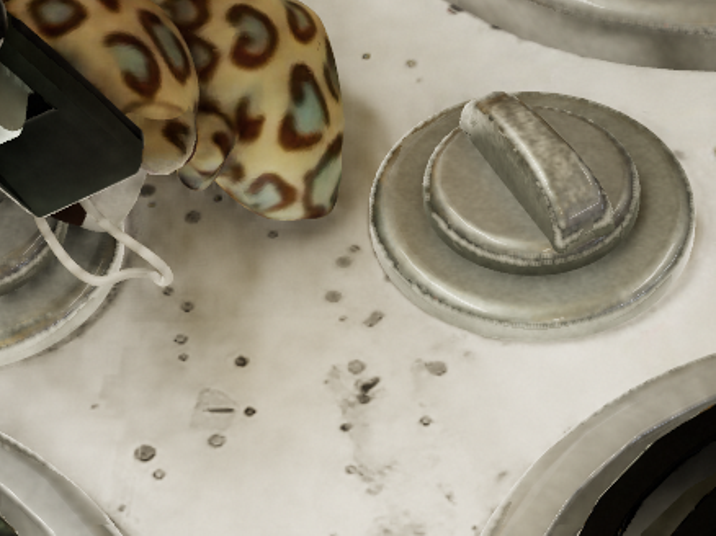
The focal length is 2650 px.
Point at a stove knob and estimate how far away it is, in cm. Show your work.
Position in the image: (494, 216)
Opposite edges: (428, 160), (634, 221)
Size in pixels = √((634 − 428)² + (221 − 160)²) = 215 px
Actual size ≈ 3.5 cm
Depth = focal length × actual size ÷ size in pixels = 2650 × 3.5 ÷ 215 = 43.1 cm
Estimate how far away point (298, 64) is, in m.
0.434
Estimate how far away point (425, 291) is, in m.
0.429
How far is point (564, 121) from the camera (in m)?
0.445
